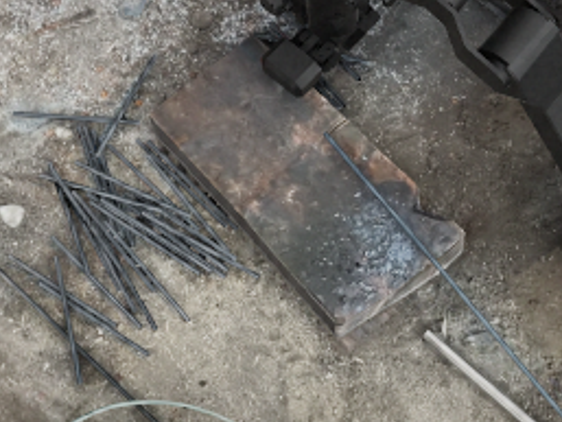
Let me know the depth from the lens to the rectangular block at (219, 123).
The camera is 1.82 m from the rectangular block at (219, 123).

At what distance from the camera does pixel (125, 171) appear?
1.87 m, roughly.

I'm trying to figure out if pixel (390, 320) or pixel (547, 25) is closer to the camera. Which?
That would be pixel (547, 25).

